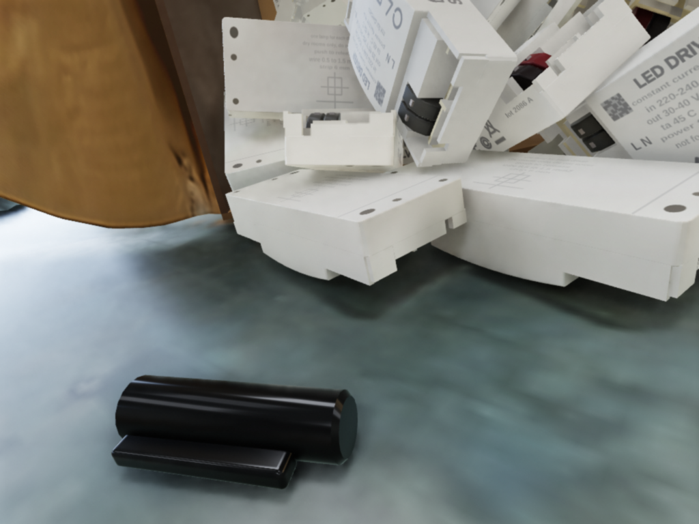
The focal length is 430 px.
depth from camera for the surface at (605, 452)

6.6 cm.

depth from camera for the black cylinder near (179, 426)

7.5 cm.

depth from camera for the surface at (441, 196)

11.4 cm.

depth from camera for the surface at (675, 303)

9.5 cm.

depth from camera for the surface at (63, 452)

8.8 cm.

